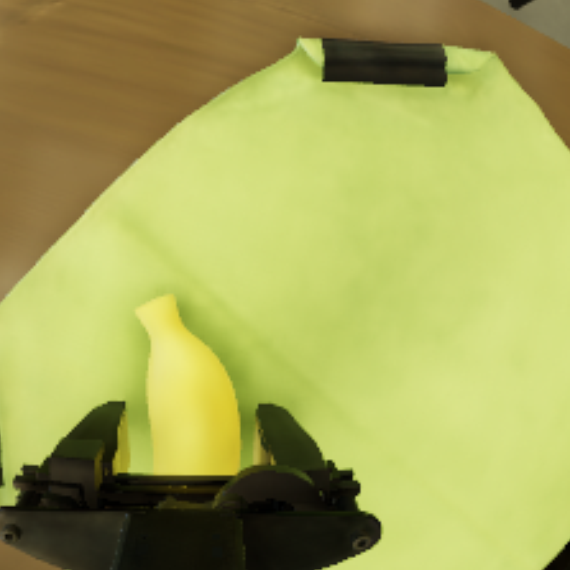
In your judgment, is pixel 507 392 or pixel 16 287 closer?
pixel 16 287

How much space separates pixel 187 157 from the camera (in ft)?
0.553

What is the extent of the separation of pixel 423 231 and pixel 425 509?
5.00 inches

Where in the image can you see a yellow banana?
(177, 382)

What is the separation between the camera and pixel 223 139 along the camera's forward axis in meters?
0.169

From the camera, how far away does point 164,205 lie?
0.559ft

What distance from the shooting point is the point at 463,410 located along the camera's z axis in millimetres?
203

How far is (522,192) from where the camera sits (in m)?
0.190

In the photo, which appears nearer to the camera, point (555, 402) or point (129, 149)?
point (129, 149)

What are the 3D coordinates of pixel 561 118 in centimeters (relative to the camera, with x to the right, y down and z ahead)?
(12.5, -6.8, 19.0)

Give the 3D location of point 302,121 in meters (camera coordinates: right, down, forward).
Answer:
(0.007, -0.058, 0.172)

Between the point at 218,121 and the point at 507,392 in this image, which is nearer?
the point at 218,121

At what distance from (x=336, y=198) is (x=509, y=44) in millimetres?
105

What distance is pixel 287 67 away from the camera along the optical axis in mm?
167

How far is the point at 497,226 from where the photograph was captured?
0.190 metres

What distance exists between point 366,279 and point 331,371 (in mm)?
38

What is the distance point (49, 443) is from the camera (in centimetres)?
18.1

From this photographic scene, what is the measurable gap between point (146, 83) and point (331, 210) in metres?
0.082
